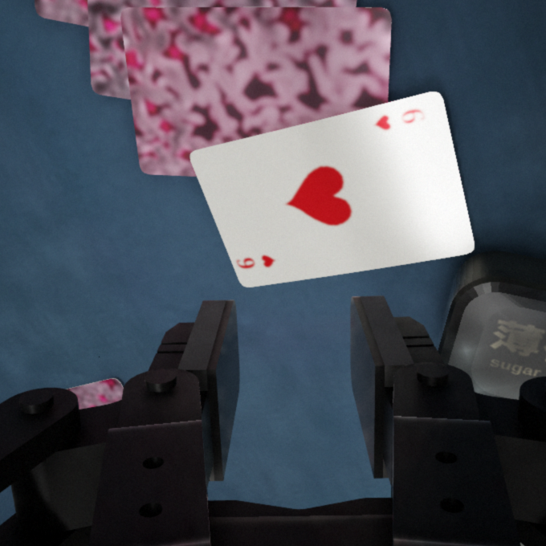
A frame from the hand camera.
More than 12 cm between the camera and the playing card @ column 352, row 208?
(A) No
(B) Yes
B
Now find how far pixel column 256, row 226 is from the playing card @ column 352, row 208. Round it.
4 cm.
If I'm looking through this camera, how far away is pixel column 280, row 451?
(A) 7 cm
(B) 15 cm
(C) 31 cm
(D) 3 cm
C
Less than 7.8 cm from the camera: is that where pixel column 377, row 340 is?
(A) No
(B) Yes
A
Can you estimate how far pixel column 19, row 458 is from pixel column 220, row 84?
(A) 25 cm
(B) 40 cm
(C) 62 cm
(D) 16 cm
D
